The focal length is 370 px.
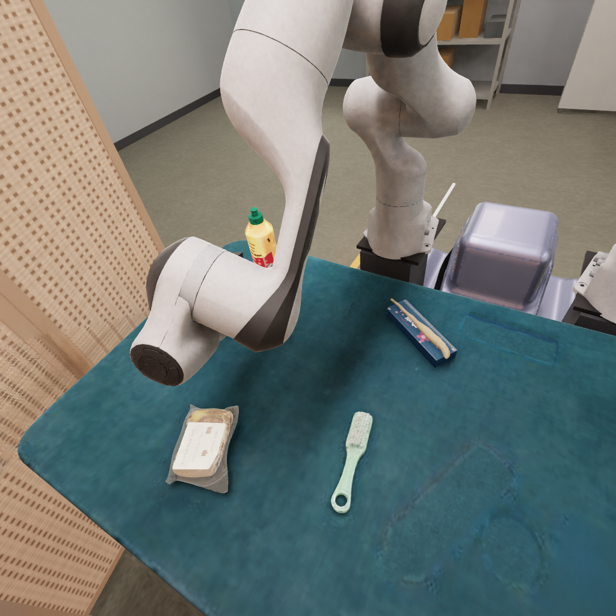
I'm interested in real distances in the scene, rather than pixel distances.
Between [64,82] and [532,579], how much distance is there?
124.3 cm

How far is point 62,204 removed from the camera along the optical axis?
830 mm

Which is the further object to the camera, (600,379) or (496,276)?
(496,276)

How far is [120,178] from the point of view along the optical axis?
1008 mm

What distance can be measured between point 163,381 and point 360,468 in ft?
1.110

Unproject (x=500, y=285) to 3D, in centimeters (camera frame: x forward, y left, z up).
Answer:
(94.2, -49.7, 5.8)

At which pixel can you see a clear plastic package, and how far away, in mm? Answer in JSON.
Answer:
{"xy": [195, 441], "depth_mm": 608}

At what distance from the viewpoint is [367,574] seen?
488 millimetres

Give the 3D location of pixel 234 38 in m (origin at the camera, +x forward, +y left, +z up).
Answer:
(0.357, 0.071, 0.263)

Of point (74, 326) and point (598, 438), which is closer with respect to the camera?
point (598, 438)

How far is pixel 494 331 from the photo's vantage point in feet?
2.422

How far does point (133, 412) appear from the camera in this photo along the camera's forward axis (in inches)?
27.68

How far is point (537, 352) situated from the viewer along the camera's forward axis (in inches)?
27.29

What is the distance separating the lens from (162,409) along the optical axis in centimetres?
70.0

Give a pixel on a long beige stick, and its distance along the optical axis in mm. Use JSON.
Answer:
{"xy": [446, 354], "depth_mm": 673}

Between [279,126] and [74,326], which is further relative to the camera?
[74,326]

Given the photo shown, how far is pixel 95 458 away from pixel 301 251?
1.800 ft

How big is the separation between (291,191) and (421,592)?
1.712 feet

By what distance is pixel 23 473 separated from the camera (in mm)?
797
